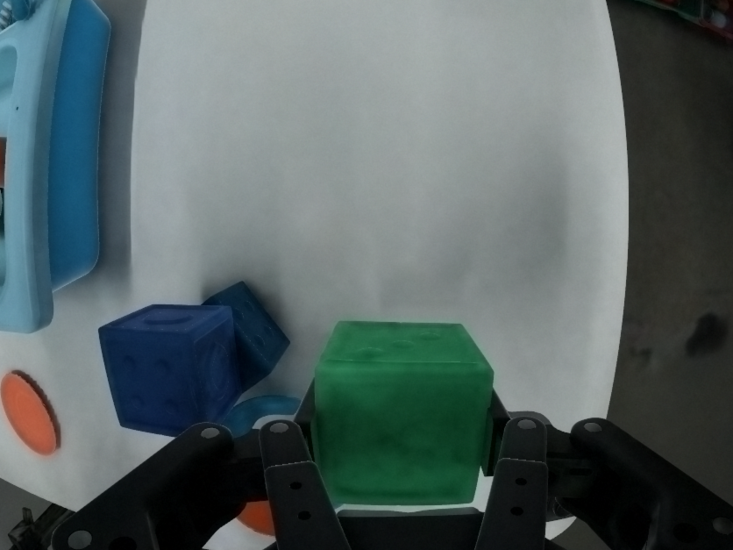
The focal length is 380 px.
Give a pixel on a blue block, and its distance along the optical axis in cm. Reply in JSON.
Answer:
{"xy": [174, 382], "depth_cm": 15.2}

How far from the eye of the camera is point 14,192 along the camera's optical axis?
0.150 meters

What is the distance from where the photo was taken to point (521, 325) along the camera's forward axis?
252mm

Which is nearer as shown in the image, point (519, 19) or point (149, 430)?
point (149, 430)

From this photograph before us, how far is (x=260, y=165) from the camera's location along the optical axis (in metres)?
0.240

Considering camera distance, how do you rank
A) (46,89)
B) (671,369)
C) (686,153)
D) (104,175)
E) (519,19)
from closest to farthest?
(46,89) < (519,19) < (104,175) < (686,153) < (671,369)

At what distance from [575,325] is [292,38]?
29.0 centimetres

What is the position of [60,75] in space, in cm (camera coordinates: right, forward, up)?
(-20.4, 16.9, 12.9)

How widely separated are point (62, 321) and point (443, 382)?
1.097ft

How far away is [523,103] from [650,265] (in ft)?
3.546

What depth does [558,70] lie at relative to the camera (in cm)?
22.2

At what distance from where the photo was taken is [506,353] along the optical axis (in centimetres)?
25.5

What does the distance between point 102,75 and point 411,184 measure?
0.855 feet

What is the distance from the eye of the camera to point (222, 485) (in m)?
0.087

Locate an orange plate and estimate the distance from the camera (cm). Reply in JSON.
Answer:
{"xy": [23, 417], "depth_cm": 28.3}

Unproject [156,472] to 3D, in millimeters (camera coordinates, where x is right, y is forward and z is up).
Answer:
(-49, 71, -45)

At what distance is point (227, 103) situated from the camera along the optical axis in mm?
234

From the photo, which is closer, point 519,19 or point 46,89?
point 46,89

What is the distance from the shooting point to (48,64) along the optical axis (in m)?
0.147
